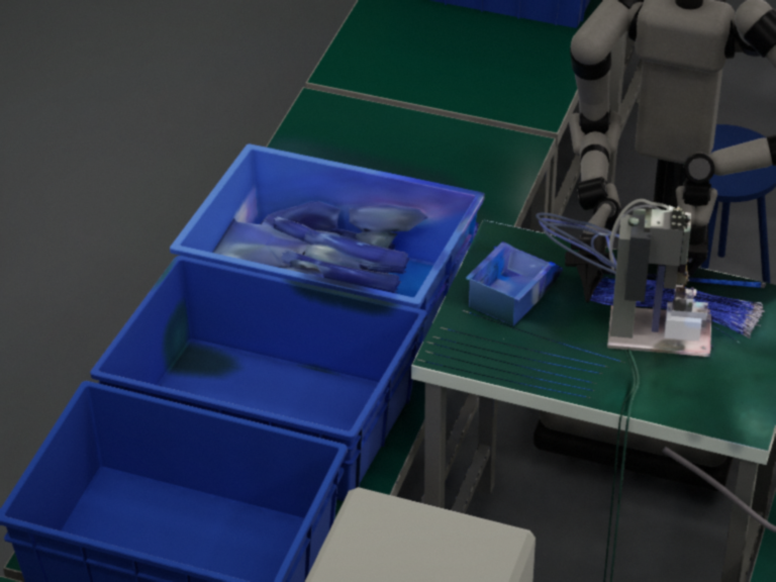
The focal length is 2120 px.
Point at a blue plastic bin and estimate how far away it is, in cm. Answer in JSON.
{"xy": [509, 289], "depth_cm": 458.0}
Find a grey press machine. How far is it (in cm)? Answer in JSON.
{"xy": [639, 234], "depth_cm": 425.9}
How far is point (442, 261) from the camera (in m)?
4.725
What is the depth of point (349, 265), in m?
4.868
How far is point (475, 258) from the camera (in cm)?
466.1
